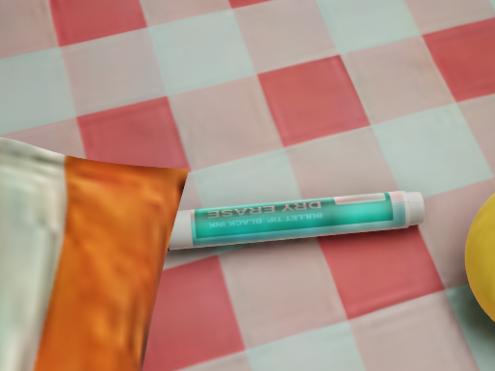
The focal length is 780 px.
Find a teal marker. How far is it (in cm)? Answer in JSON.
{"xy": [195, 224], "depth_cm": 29.9}
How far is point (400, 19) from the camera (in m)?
0.37
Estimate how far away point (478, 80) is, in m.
0.36
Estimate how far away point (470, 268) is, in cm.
27.8
